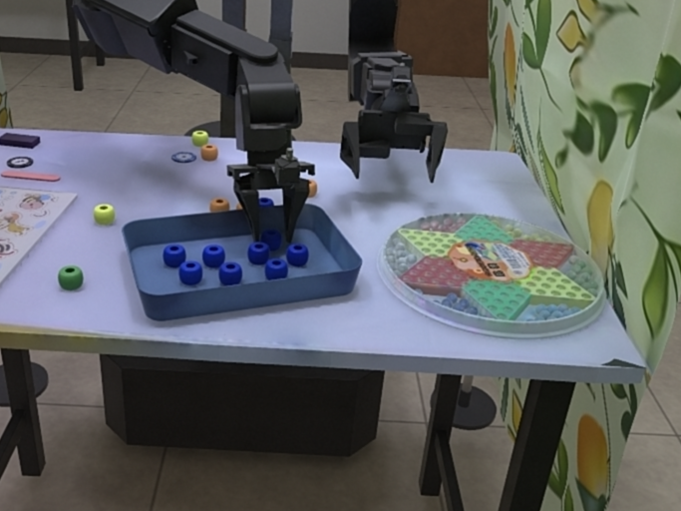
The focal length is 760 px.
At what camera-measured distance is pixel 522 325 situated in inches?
33.58

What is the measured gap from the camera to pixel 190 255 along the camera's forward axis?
0.954 meters

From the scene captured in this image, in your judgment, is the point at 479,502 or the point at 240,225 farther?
the point at 479,502

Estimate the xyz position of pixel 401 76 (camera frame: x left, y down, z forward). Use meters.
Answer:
(-0.081, -0.241, 1.024)

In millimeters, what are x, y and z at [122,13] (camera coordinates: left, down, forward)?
(287, -317, 974)

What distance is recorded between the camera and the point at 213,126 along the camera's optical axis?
2.162 metres

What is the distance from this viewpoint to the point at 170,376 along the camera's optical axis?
1.540 m

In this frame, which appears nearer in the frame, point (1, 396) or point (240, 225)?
point (240, 225)

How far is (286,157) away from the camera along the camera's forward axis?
867 millimetres

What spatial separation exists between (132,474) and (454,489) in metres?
0.684

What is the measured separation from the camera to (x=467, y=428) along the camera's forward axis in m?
1.822

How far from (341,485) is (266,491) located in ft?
0.528

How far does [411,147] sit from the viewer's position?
1126mm

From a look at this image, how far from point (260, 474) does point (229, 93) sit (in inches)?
37.30

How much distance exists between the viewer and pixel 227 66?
96.1 centimetres

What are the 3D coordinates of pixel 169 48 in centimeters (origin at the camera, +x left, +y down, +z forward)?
(23.0, -27.7, 100.0)

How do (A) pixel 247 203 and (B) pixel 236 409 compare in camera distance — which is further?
(B) pixel 236 409

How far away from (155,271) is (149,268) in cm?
1.1

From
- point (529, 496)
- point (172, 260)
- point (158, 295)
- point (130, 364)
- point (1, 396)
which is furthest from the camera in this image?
point (1, 396)

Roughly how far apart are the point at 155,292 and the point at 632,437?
138.9 cm

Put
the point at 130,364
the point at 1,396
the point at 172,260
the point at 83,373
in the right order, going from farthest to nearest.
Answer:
the point at 83,373 → the point at 1,396 → the point at 130,364 → the point at 172,260

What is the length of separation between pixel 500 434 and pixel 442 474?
1.286 ft

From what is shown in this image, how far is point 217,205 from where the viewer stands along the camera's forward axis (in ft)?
3.424
